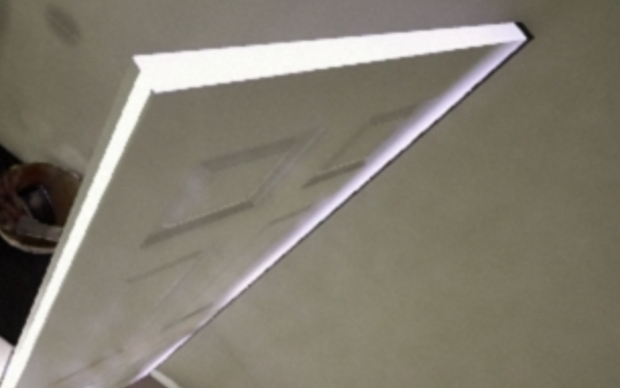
The Euclidean distance from the surface at column 39, row 76 to the door at pixel column 157, row 232 measures one hundred two centimetres.
The actual distance between the surface at column 5, row 317 and the surface at column 7, row 305 is close to four centimetres.
From where the picture was taken, the surface at column 7, row 43 is about one hundred thirty-nine centimetres away.
